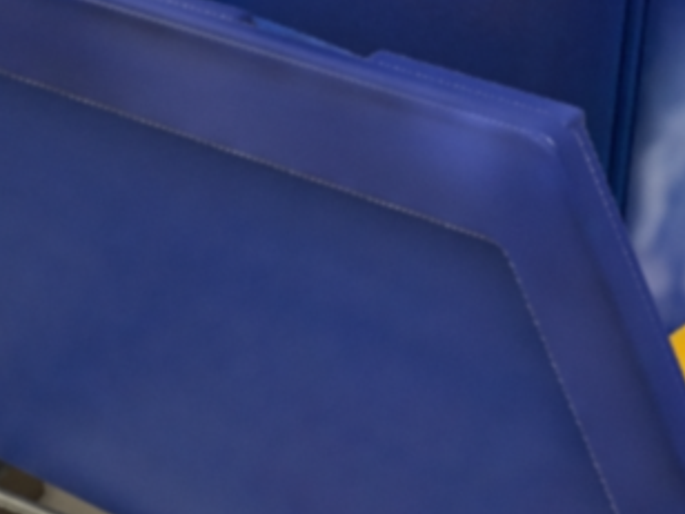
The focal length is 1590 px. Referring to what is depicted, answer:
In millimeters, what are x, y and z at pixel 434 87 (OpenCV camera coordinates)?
(13, -24, 227)

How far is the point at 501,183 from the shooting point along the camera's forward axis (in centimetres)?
22.2

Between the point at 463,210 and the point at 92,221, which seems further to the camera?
the point at 92,221

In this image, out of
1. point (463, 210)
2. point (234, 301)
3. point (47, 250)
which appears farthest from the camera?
point (47, 250)

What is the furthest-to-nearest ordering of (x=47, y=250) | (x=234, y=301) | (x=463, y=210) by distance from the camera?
(x=47, y=250) → (x=234, y=301) → (x=463, y=210)

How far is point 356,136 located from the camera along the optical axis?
0.234 metres

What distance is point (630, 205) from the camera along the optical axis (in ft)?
1.216

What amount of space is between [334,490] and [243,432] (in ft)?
0.069

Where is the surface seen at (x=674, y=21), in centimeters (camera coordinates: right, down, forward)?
(7.3, -5.2, 34.3)

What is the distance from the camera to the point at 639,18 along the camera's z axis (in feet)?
1.133

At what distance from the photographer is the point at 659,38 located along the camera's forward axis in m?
0.347

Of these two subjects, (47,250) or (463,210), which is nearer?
(463,210)

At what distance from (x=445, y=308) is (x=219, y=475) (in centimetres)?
8.3

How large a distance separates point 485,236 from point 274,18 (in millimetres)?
196

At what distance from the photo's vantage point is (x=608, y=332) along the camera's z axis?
22.3cm

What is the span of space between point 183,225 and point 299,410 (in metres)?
0.039

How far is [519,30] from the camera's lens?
368mm

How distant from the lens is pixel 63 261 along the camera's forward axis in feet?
1.007

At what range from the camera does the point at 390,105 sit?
0.228 meters

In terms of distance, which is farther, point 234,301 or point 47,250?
point 47,250

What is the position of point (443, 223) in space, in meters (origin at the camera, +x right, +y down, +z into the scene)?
(0.015, -0.005, 0.233)

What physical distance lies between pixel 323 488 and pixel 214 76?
0.286 ft

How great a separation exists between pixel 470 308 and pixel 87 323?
0.314ft
